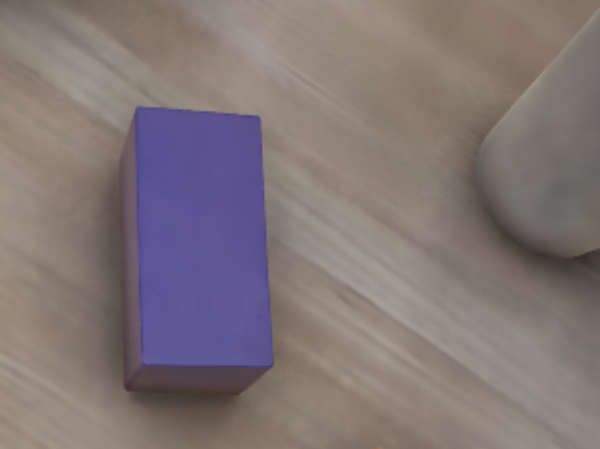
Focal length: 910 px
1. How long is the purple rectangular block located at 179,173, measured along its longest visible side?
83 mm
